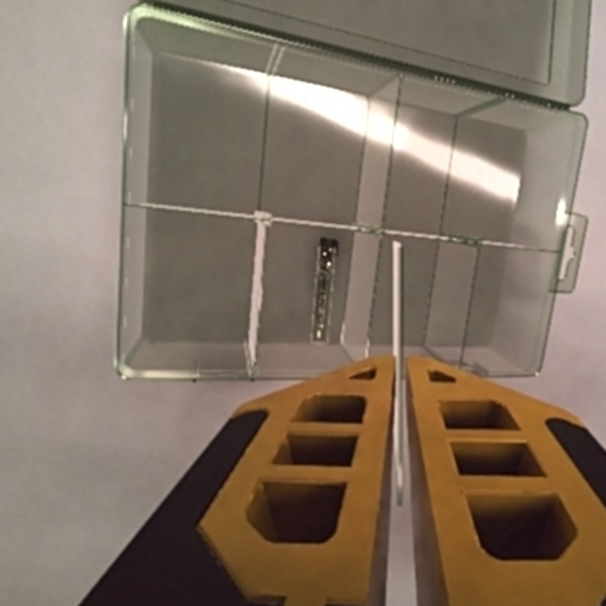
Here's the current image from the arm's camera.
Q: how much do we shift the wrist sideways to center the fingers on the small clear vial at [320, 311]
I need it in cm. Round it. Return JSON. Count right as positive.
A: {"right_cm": -3}
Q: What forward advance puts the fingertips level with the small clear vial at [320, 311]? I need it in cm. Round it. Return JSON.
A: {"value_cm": 9}
